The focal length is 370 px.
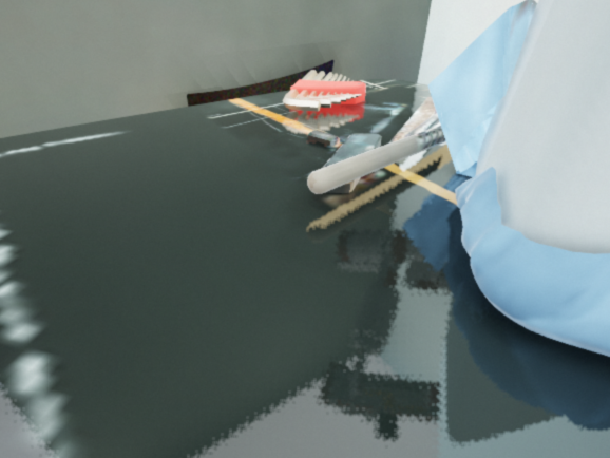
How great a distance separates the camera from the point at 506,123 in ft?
0.714

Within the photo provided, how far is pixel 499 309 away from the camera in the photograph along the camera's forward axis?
16.1 centimetres

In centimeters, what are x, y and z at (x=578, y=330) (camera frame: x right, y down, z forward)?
(10.2, 3.8, 13.8)

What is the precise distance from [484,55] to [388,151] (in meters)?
0.085

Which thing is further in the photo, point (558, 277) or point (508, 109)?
point (508, 109)

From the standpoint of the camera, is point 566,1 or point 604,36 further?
point 566,1

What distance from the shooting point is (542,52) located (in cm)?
18.6

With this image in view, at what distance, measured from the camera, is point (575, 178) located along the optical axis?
13.3cm

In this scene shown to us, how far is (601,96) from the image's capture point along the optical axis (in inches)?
4.86

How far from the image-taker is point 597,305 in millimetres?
130

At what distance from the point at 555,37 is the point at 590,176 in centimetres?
8.3

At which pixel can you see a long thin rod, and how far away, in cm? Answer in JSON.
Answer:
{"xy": [324, 184], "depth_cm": 22.6}

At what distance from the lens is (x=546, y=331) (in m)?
0.148

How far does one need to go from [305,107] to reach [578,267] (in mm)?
326

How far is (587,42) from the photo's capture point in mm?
137

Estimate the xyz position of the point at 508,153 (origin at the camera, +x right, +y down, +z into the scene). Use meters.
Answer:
(0.107, -0.039, 0.197)

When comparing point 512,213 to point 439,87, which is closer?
point 512,213

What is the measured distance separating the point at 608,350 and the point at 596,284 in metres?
0.031
